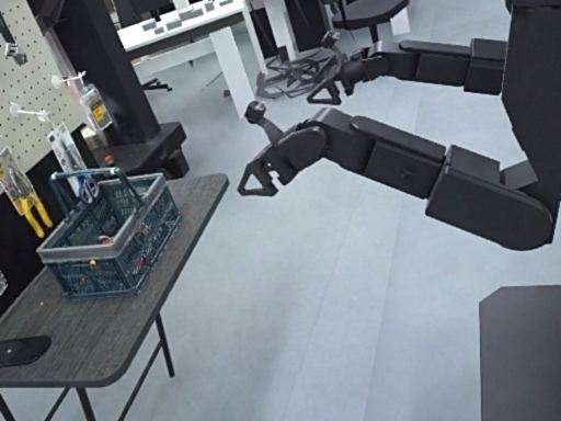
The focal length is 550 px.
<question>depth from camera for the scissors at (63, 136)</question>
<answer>approx. 1.34 m</answer>
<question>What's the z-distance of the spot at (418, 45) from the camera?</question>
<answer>approx. 1.20 m</answer>
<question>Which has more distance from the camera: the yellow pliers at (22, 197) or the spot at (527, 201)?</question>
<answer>the yellow pliers at (22, 197)</answer>
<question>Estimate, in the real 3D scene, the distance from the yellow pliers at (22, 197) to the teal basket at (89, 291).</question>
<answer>approx. 0.27 m</answer>
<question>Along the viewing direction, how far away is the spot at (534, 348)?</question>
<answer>approx. 1.40 m</answer>
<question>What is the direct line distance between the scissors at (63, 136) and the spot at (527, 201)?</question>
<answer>approx. 1.05 m</answer>
